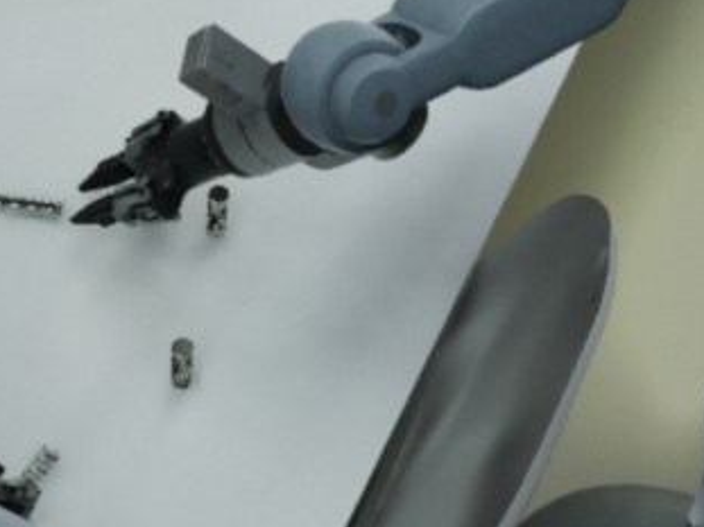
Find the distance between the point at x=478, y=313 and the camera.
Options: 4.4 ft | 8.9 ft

4.4 ft

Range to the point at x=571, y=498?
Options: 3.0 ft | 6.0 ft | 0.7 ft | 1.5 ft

6.0 ft

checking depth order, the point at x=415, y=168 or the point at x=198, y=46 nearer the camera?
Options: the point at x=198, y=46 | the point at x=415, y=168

the point at x=198, y=46

